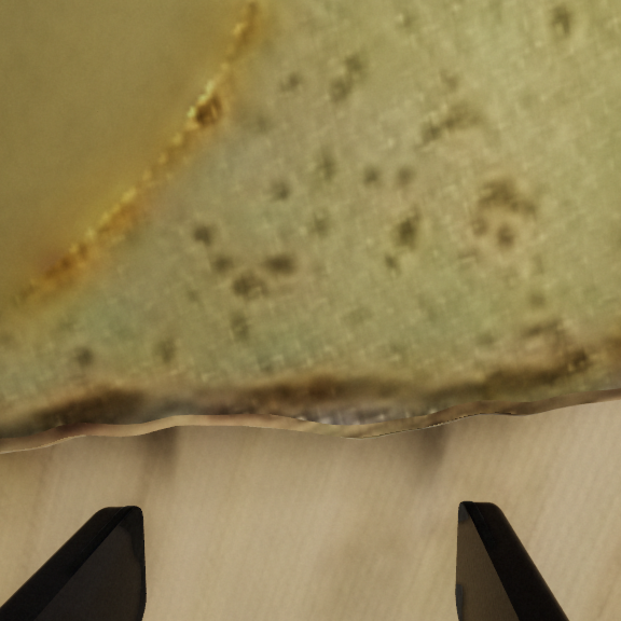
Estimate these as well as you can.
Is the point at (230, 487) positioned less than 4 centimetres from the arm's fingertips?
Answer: Yep.
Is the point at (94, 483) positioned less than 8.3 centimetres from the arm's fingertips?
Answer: Yep.
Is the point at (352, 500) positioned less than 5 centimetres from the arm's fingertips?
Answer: Yep.
